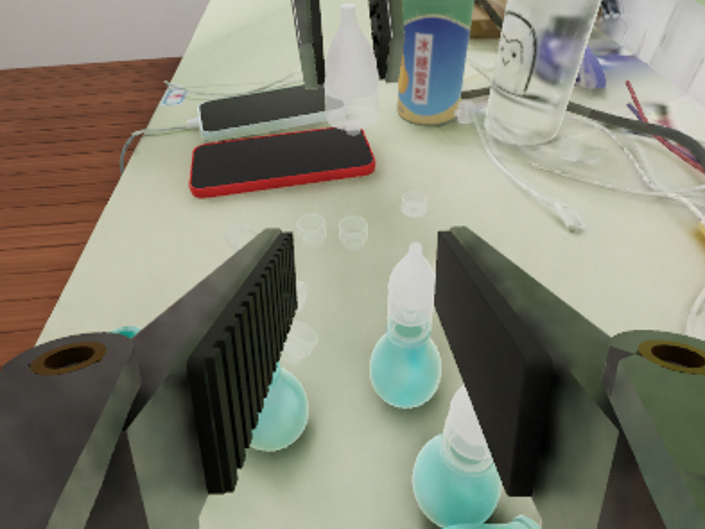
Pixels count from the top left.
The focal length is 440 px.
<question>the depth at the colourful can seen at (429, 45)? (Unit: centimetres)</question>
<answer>around 38.5 cm</answer>
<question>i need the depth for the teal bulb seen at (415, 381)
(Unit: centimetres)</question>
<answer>around 20.7 cm</answer>
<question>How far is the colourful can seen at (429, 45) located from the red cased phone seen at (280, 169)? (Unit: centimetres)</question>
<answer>around 16.5 cm</answer>
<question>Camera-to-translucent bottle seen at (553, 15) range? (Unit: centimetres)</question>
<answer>around 32.8 cm</answer>
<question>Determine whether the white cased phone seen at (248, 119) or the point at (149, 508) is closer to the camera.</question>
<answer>the point at (149, 508)</answer>
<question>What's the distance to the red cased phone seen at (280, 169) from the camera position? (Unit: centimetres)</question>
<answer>around 37.6 cm</answer>
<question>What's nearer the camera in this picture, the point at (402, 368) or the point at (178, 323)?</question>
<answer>the point at (178, 323)</answer>
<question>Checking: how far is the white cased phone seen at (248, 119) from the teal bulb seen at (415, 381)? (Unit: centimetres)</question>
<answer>around 33.4 cm</answer>
